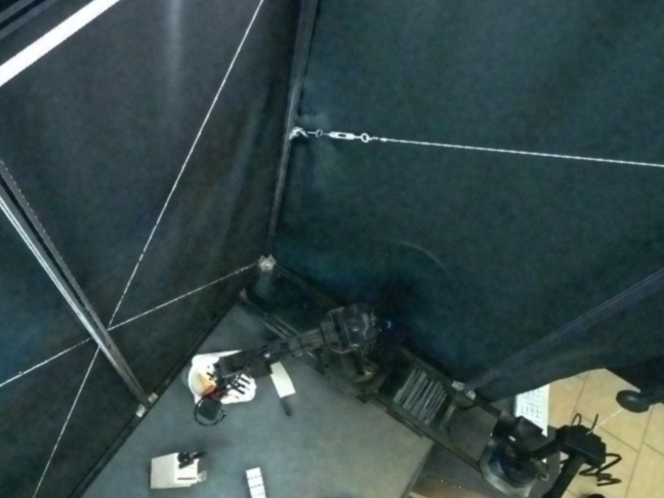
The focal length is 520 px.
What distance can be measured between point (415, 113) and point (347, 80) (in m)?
0.140

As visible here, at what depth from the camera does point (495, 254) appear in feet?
3.781

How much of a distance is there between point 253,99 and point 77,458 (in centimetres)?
94.9

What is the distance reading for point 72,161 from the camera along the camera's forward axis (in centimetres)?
58.9

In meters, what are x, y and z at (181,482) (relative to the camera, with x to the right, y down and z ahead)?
(-0.383, 0.593, 1.271)

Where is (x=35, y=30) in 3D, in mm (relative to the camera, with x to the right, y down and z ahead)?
(-273, -202, 447)

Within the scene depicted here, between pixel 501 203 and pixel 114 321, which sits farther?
pixel 501 203

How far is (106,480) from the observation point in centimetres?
134.6

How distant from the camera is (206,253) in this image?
119.8 cm

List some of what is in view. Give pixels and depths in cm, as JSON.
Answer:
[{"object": "white utensil container", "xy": [165, 472], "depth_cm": 130.1}]

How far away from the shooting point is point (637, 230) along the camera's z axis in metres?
0.905

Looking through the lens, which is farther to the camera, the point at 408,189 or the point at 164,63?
the point at 408,189

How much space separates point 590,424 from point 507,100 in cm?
215.3

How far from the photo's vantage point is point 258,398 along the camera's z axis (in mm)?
1531

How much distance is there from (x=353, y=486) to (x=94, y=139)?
1231mm

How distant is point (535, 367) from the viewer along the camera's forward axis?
4.774 feet

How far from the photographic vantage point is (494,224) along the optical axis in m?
1.092

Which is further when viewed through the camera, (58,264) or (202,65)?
(202,65)
